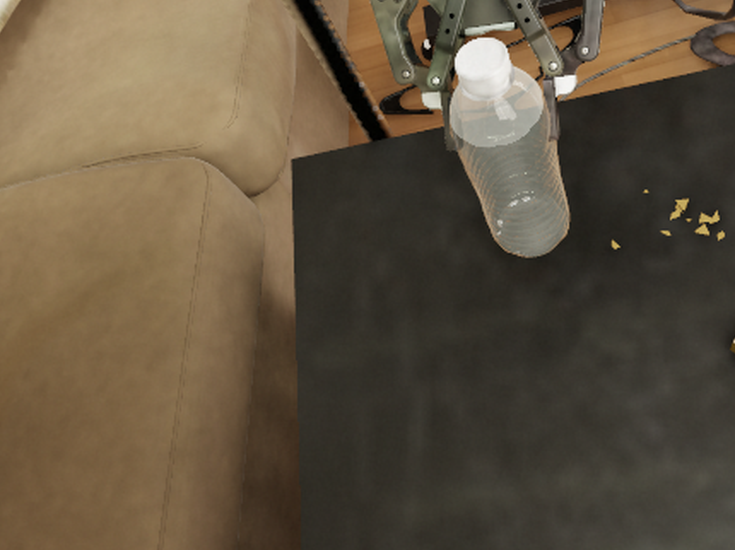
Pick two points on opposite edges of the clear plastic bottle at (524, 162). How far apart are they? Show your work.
Actual size ≈ 5.8 cm
Endpoints: (469, 179), (557, 152)
Size in pixels = √((557 - 469)² + (179 - 152)²) = 92 px
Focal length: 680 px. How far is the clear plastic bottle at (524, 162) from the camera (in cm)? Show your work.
Distance = focal length × actual size / size in pixels = 680 × 5.8 / 92 = 42.9 cm
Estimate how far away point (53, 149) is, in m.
0.75
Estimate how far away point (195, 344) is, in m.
0.61
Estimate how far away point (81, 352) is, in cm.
61.3
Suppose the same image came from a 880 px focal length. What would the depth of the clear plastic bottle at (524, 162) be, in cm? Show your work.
Distance = focal length × actual size / size in pixels = 880 × 5.8 / 92 = 55.5 cm
